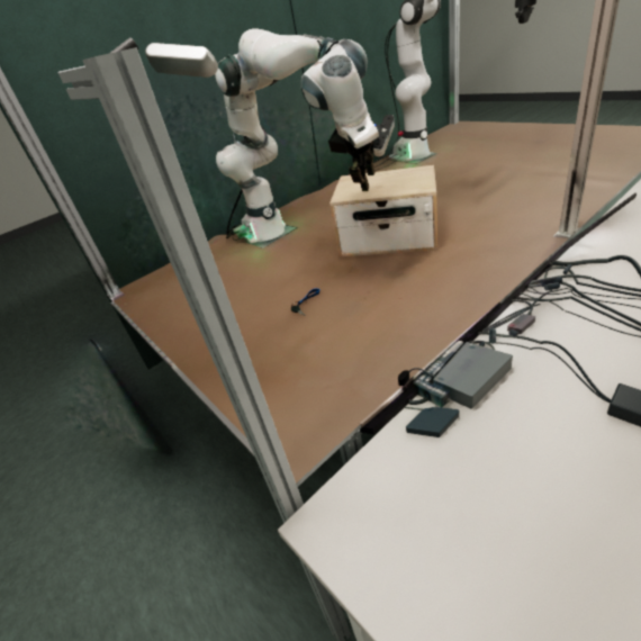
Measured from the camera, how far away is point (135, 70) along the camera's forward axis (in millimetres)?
383

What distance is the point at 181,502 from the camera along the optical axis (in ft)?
5.565

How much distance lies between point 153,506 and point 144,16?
5.920ft

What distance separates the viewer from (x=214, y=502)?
5.483 ft

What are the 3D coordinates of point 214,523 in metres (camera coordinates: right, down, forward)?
(-0.401, 0.761, 1.601)

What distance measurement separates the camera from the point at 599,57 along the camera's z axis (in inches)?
41.94

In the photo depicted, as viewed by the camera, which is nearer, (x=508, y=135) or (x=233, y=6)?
(x=233, y=6)

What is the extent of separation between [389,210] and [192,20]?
3.299 ft

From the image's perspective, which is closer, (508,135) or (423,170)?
(423,170)

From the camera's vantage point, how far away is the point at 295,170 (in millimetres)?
2014

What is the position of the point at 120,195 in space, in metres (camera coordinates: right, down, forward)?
(-0.739, -0.466, 1.531)

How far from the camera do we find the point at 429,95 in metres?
2.461

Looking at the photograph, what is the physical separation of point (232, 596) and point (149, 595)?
296 millimetres

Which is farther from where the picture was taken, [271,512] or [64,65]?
[271,512]

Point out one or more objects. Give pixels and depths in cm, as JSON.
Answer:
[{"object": "wooden box", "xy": [376, 214], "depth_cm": 139.5}, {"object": "flat dark box", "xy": [441, 418], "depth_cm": 90.5}, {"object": "dock", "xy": [475, 366], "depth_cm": 97.5}, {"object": "power supply", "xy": [635, 407], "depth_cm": 82.7}]

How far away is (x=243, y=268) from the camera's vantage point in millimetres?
1587

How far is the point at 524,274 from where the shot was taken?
4.064 ft

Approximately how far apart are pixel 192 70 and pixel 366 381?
731 millimetres
